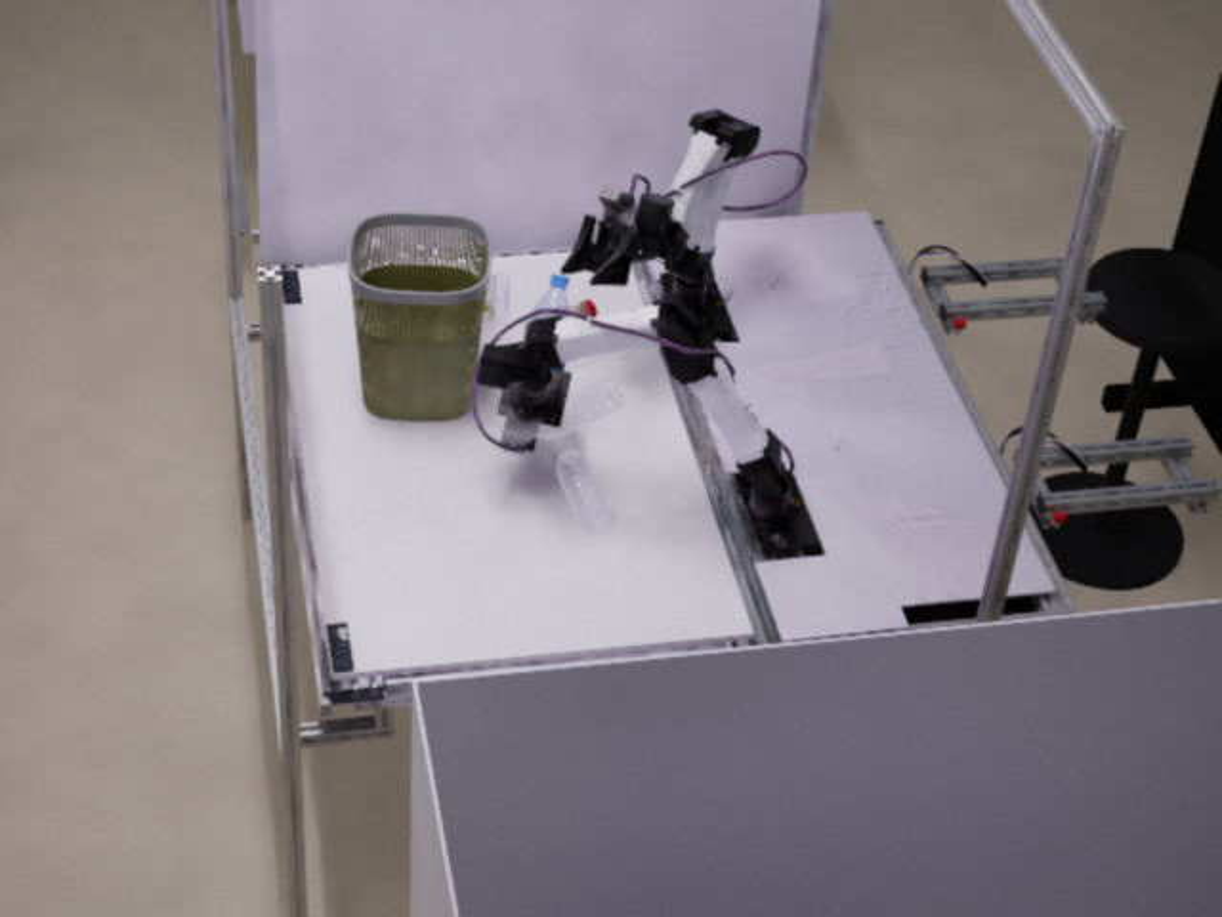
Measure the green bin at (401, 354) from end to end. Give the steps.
Actual size ≈ 38.0 cm
Edge pixels: (420, 212), (420, 422)
Size in pixels = 422 - 212 = 210 px
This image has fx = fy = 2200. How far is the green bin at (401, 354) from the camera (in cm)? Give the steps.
Distance = focal length * actual size / size in pixels = 2200 * 38.0 / 210 = 398.1 cm
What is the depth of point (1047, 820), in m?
2.601
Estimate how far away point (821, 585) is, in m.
3.746
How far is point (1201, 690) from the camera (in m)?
2.496
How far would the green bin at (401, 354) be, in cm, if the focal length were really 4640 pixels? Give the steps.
Distance = focal length * actual size / size in pixels = 4640 * 38.0 / 210 = 839.6 cm
